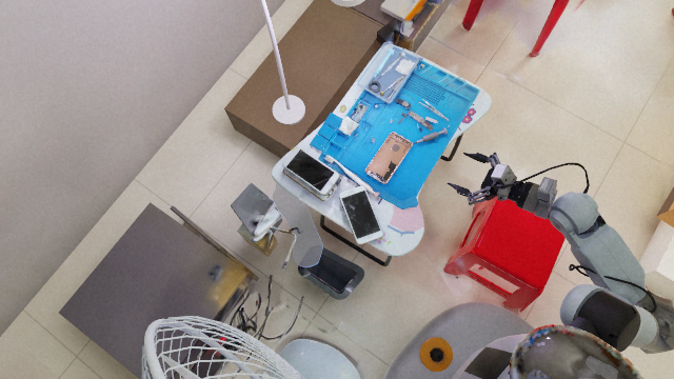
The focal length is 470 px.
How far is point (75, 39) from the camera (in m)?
1.28
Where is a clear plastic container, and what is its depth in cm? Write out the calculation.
Location: (383, 51)
Endpoints: (371, 60), (405, 82)
Span in the image = sqrt((405 - 371)**2 + (82 - 60)**2) = 40 px
True span ~ 12.7 cm
Depth = focal length * true span / span in the image = 470 * 12.7 / 40 = 149.2 cm
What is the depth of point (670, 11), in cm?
201.3
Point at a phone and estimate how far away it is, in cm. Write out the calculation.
Location: (363, 222)
Endpoints: (351, 189), (371, 240)
Span in the image = sqrt((371 - 351)**2 + (240 - 189)**2) = 55 px
True span ~ 15.5 cm
Depth = focal length * true span / span in the image = 470 * 15.5 / 55 = 132.5 cm
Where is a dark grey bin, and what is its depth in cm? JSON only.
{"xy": [330, 270], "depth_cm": 167.7}
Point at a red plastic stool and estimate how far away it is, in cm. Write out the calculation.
Location: (530, 242)
Endpoints: (465, 231), (550, 274)
Span in the image = sqrt((550 - 465)**2 + (274 - 231)**2) = 95 px
True span ~ 30.8 cm
Depth = focal length * true span / span in the image = 470 * 30.8 / 95 = 152.4 cm
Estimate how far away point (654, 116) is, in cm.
186.0
